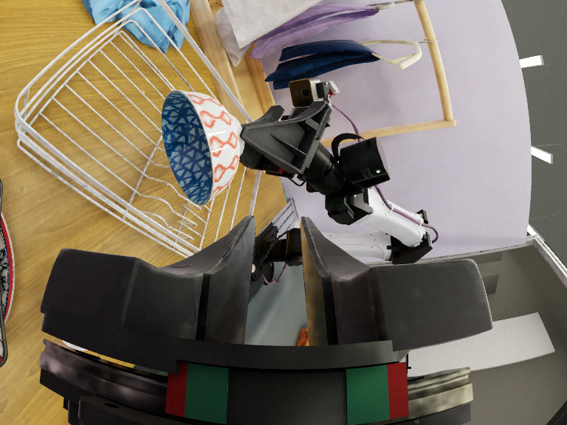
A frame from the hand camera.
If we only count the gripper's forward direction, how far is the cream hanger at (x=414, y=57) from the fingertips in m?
Projected onto the approach axis, the distance from the fingertips to the cream hanger at (x=414, y=57) comes to 0.369 m.
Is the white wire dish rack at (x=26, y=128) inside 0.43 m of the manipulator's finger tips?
Yes.
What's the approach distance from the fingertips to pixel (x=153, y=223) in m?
Projected onto the approach axis, the distance from the fingertips to pixel (x=153, y=223) comes to 0.062 m.
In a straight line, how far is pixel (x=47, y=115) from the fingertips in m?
Pixel (x=47, y=115) is located 0.354 m from the end effector's fingertips.
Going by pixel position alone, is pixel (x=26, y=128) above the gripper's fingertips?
Yes.
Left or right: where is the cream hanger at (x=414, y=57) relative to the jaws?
With respect to the fingers, the cream hanger at (x=414, y=57) is located on the right.
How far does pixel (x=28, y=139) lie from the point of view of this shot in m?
As far as I can tell, pixel (x=28, y=139) is 0.158 m from the camera.
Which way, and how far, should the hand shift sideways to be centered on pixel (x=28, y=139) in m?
Taken left-right from the claw, pixel (x=28, y=139) is located 0.251 m to the left.
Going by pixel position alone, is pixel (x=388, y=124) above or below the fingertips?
Pixel (x=388, y=124) appears above the fingertips in the picture.
